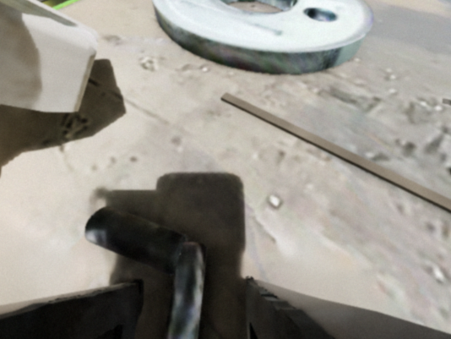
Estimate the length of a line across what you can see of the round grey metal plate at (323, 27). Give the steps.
True size ≈ 16.6 cm
Edges: (159, 25), (371, 25)
Size in the image = 371 − 159 = 212 px
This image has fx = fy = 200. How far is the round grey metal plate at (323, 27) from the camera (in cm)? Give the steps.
Distance from the camera = focal length × true size / size in the image = 200 × 16.6 / 212 = 15.7 cm
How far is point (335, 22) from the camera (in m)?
0.152
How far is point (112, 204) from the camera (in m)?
0.097
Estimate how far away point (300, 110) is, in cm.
12.9
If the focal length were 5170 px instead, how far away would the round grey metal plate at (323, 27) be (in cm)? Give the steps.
Distance from the camera = focal length × true size / size in the image = 5170 × 16.6 / 212 = 404.8 cm
